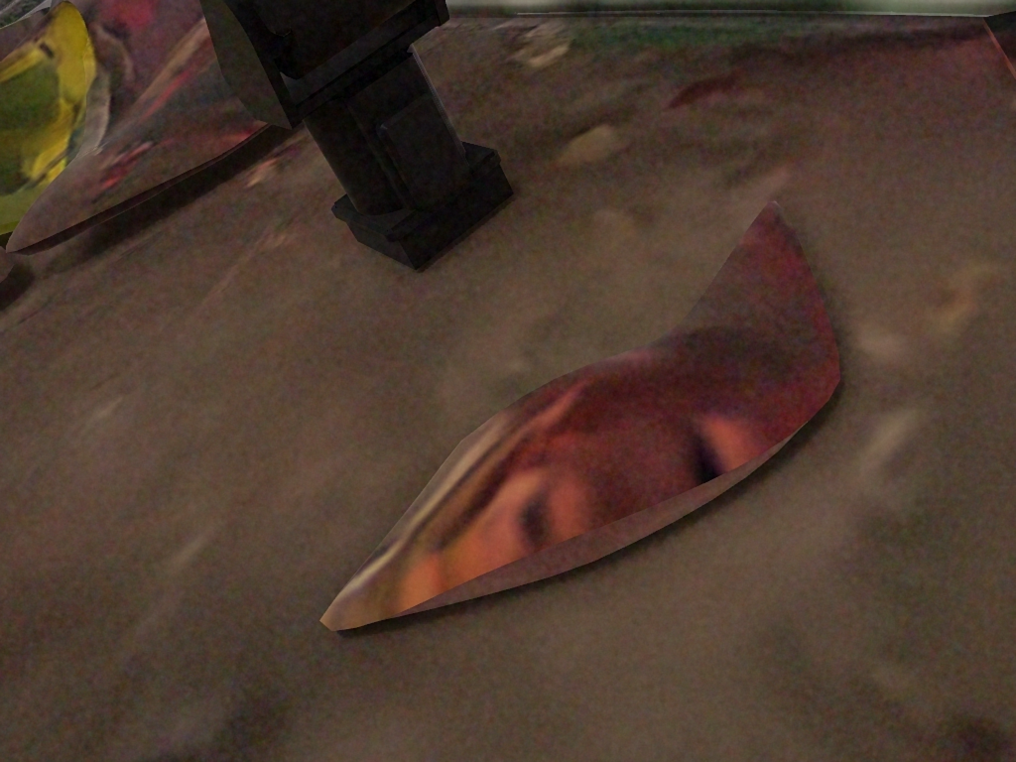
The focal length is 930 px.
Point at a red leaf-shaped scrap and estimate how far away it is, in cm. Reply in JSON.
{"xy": [523, 511], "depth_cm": 22.8}
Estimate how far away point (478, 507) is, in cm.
24.1
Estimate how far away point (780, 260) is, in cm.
28.9
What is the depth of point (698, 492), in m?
0.231
